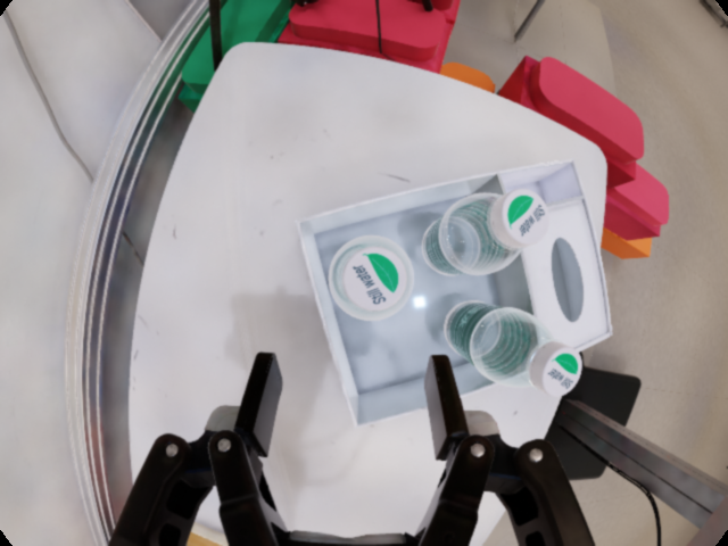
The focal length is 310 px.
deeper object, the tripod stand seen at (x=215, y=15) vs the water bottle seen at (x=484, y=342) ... the tripod stand
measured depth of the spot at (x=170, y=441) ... 0.075m
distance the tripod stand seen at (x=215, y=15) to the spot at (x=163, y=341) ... 0.459m
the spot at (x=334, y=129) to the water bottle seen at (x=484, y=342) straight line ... 0.289m
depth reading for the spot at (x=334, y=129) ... 0.342m
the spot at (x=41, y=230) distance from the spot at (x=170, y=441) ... 0.496m
